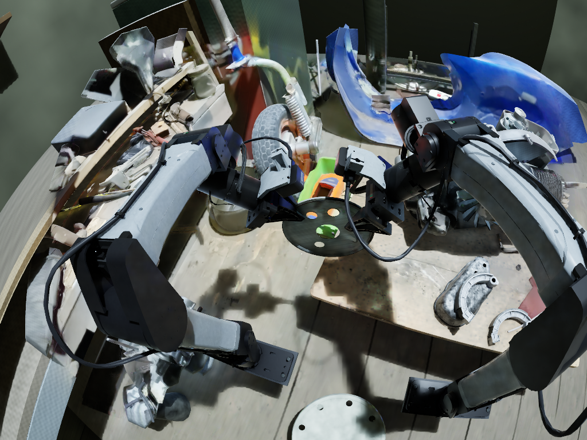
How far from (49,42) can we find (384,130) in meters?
1.771

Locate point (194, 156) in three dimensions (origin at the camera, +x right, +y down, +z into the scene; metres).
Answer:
(-0.126, -0.081, 0.323)

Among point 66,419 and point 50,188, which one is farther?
point 66,419

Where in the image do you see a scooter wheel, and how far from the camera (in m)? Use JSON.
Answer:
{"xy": [284, 117], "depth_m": 0.900}

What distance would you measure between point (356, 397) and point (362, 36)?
87.67 inches

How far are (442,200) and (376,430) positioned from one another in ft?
1.916

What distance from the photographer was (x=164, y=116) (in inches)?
27.29

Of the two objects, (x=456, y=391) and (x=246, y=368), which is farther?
(x=246, y=368)

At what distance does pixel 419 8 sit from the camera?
1380 millimetres

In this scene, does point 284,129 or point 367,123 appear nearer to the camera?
point 284,129

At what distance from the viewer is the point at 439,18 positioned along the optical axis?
1383 mm

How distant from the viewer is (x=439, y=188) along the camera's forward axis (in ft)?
0.956

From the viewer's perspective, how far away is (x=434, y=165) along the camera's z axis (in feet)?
0.959

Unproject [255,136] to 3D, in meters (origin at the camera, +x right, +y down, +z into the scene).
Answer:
(-0.124, -0.278, 0.862)

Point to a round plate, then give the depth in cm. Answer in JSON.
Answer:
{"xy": [307, 232], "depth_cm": 55.3}

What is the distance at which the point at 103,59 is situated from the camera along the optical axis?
41.60 inches

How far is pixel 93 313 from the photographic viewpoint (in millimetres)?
220

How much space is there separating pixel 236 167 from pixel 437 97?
1.252 metres

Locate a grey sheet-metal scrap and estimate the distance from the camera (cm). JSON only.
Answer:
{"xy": [141, 57], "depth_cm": 54.2}

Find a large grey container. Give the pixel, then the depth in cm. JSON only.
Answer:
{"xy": [90, 119], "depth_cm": 52.5}

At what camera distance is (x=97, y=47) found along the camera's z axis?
3.252 ft
